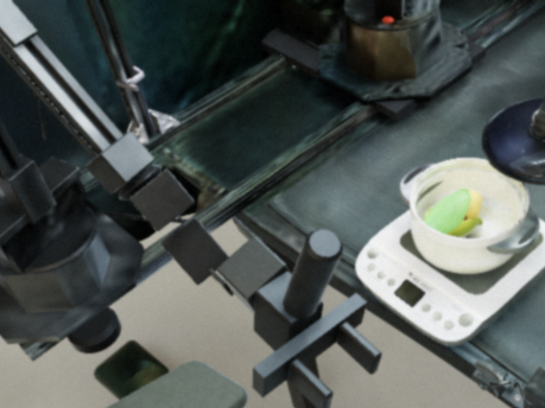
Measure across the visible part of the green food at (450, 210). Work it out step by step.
Real size ≈ 3.1 cm
Endpoints: (440, 200), (461, 221)
Size in pixels = √((461 - 440)² + (221 - 200)²) = 30 px
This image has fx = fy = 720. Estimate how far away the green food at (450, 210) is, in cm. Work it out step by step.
Distance = focal length · real size / size in pixels = 720 · 3.1 / 30 = 74.4 cm
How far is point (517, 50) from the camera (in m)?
1.009
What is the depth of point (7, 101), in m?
0.819
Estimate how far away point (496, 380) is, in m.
0.642
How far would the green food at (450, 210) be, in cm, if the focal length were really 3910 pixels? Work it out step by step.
Distance = focal length · real size / size in pixels = 3910 · 3.1 / 30 = 404.0 cm
